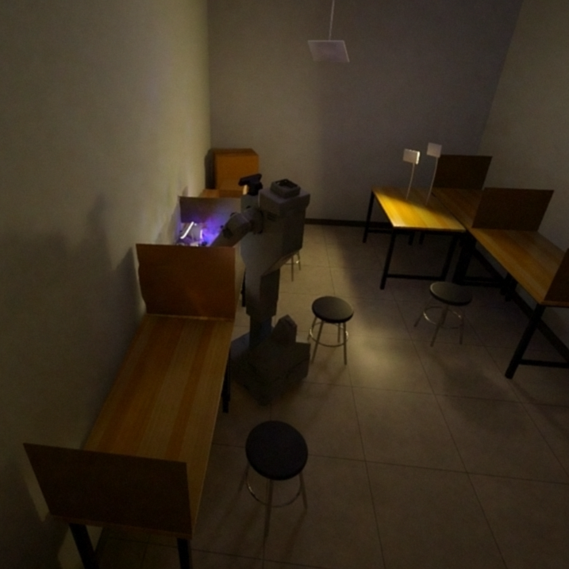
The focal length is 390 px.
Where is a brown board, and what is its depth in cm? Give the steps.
Position in the image: (191, 274)
Opposite edges: (139, 278), (234, 282)
Size in the image = √((234 − 139)² + (282 − 278)²) = 95 px
Physical size ≈ 58.2 cm
Depth = focal length × physical size ÷ size in the image = 390 × 58.2 ÷ 95 = 238.9 cm
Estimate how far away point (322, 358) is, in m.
3.184
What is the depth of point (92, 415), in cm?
179.4
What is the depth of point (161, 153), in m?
2.781
